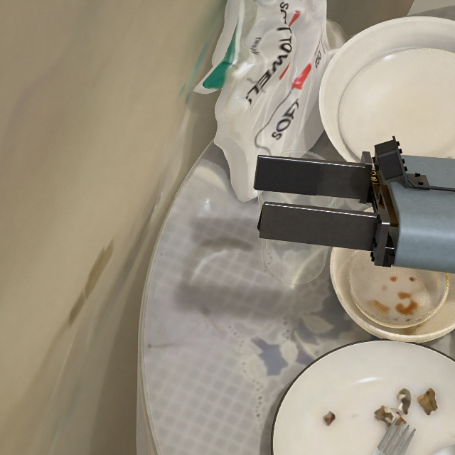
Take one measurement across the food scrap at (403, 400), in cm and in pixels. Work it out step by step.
Real span ≈ 2.4 cm
Edge pixels: (403, 388), (405, 414)
Apparent span = sqrt((405 - 403)^2 + (414 - 388)^2) = 26 px
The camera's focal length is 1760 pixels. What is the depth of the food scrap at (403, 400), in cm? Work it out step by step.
Depth = focal length * real span / apparent span = 1760 * 2.4 / 26 = 162.5 cm
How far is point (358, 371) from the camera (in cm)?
157.9
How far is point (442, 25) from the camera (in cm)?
170.1
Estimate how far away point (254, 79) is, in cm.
163.5
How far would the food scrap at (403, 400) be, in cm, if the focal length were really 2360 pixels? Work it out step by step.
Depth = focal length * real span / apparent span = 2360 * 2.4 / 26 = 217.8 cm
